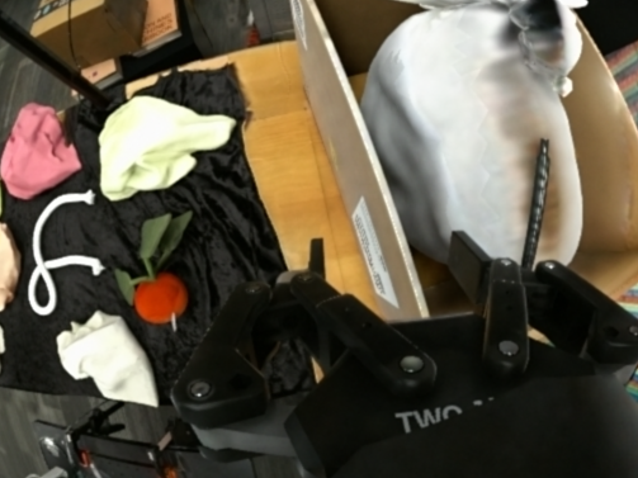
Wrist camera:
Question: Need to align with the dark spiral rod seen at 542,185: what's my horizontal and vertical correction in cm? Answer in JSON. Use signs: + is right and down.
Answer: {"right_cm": 11.0, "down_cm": -2.8}

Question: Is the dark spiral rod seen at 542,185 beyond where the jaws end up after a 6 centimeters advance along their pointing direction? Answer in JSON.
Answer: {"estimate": false}

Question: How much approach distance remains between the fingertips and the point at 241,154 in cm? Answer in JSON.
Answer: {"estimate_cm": 37.8}

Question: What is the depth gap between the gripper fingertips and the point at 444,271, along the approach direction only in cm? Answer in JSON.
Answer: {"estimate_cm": 28.7}

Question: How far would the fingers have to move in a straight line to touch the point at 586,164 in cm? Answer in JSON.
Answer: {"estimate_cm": 30.0}

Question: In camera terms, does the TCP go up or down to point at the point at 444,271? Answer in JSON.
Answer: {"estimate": "down"}

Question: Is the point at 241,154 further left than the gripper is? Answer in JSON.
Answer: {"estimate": true}

